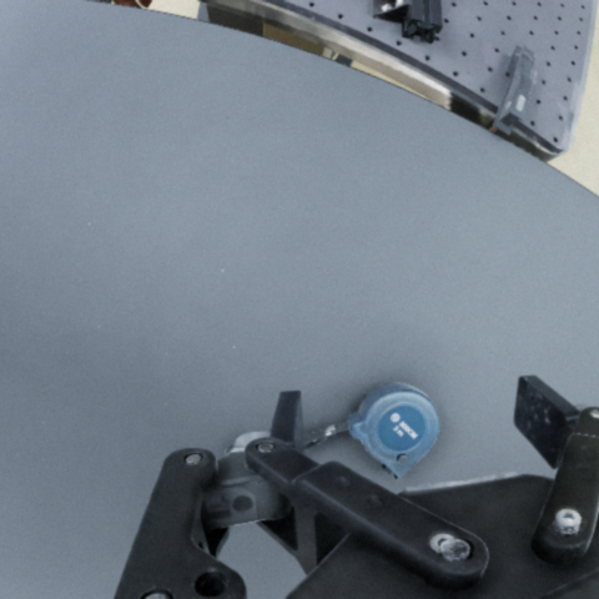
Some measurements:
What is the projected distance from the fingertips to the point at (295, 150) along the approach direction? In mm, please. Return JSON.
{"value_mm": 183}

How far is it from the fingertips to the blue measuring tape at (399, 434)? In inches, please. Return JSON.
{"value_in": 5.5}

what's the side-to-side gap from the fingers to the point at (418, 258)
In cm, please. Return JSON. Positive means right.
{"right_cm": 4.5}

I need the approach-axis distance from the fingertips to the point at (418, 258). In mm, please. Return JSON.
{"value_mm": 174}

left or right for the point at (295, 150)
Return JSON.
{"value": "left"}

